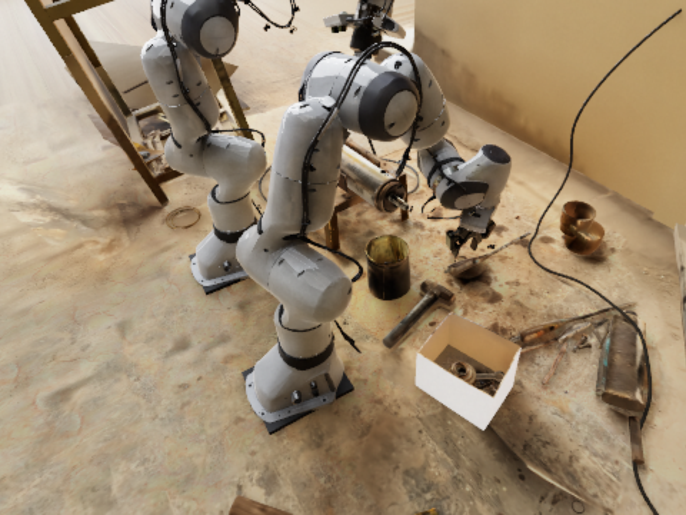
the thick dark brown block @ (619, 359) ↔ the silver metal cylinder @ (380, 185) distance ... 684 mm.
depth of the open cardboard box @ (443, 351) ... 1092 mm.
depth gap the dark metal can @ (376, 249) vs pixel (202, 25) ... 402 mm.
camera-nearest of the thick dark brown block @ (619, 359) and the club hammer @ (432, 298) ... The thick dark brown block.
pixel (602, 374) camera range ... 1011 mm.
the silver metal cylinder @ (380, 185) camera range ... 1190 mm.
